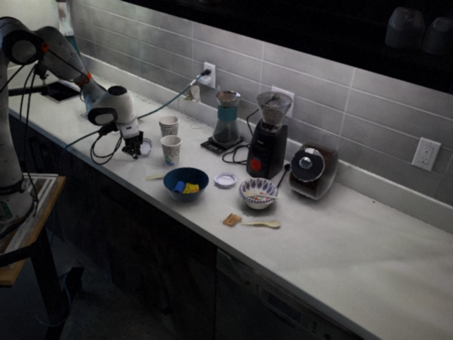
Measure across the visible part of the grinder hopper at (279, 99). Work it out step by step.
Physical size ≈ 13.7 cm
Endpoints: (257, 99), (292, 99)
Size in the image = 292 - 257 = 35 px
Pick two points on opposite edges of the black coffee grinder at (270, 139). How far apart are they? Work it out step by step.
Physical size ≈ 14.7 cm
Endpoints: (252, 137), (286, 142)
Size in the image = √((286 - 252)² + (142 - 137)²) = 34 px
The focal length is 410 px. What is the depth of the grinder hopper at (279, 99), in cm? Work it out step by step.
Depth = focal length × physical size / size in the image = 410 × 13.7 / 35 = 160.5 cm
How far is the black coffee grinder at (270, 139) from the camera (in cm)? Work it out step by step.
Depth = focal length × physical size / size in the image = 410 × 14.7 / 34 = 177.3 cm
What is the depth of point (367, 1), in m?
1.36
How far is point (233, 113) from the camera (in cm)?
184.8
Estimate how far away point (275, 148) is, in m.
1.66
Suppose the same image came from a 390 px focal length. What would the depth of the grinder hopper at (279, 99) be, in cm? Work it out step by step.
Depth = focal length × physical size / size in the image = 390 × 13.7 / 35 = 152.7 cm
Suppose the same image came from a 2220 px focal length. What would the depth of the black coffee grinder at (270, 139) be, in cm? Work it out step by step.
Depth = focal length × physical size / size in the image = 2220 × 14.7 / 34 = 959.8 cm
